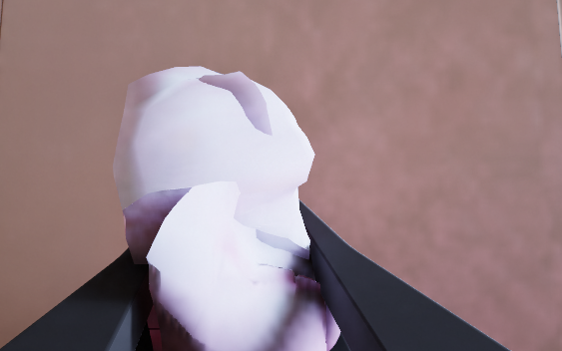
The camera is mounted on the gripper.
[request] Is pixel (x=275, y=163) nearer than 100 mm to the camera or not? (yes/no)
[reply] yes
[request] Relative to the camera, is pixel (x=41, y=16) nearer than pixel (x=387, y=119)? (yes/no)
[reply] no
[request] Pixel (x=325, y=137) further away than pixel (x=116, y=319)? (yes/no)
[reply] yes
